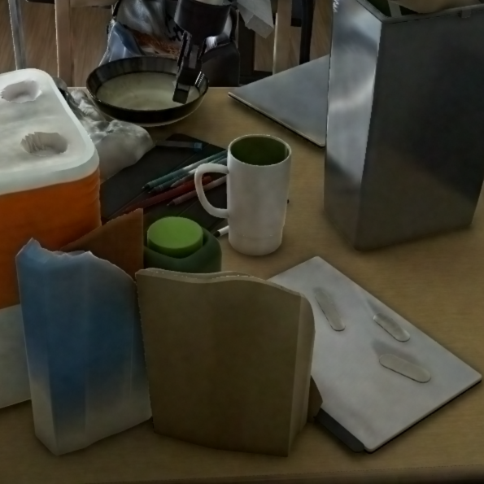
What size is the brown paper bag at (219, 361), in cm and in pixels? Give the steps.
Real span ~ 17.1 cm
Edge pixels: (146, 369), (313, 352)
Apparent span = sqrt((313 - 146)**2 + (369 - 352)**2) = 168 px
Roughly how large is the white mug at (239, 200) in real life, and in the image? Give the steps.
Real span ~ 15.6 cm
Edge pixels: (234, 248), (247, 135)
Apparent span = sqrt((247 - 234)**2 + (248 - 135)**2) = 114 px
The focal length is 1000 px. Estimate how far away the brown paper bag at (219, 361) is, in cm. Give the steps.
Depth = focal length * real span / apparent span = 1000 * 17.1 / 168 = 101.8 cm
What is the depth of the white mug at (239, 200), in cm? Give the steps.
Depth = focal length * real span / apparent span = 1000 * 15.6 / 114 = 136.8 cm
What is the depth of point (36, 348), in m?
0.979
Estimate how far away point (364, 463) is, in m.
1.062
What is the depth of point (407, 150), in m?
1.308
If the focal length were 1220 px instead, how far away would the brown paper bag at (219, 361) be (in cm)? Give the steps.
Depth = focal length * real span / apparent span = 1220 * 17.1 / 168 = 124.2 cm
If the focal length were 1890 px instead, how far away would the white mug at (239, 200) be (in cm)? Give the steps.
Depth = focal length * real span / apparent span = 1890 * 15.6 / 114 = 258.6 cm
